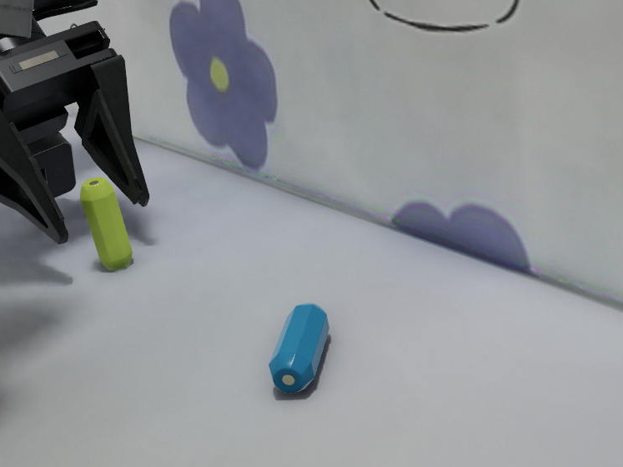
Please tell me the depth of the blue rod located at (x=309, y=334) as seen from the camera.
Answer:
That's 428 mm.
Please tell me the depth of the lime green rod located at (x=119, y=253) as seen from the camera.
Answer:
That's 556 mm.
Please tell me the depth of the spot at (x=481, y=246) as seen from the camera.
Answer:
That's 496 mm.
